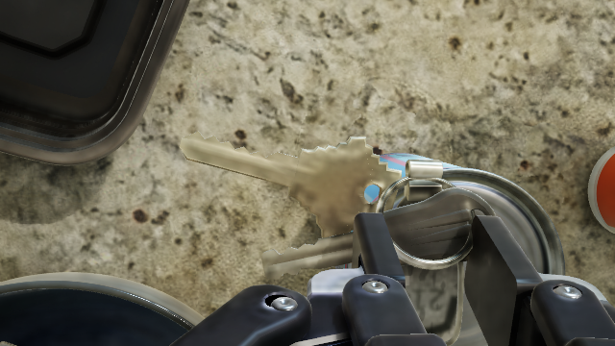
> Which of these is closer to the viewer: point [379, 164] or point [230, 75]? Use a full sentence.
Of point [379, 164] and point [230, 75], the camera is closer to point [379, 164].
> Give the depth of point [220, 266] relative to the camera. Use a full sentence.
The camera is separated from point [220, 266] by 337 mm.
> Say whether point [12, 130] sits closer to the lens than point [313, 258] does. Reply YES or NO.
NO
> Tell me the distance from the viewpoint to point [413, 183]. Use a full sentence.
From where the picture was taken, point [413, 183] is about 176 mm away.
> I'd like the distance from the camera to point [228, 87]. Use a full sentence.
In this image, the depth of point [228, 87] is roughly 330 mm.
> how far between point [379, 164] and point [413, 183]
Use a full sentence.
The distance from point [379, 164] to point [413, 183] is 10 mm.
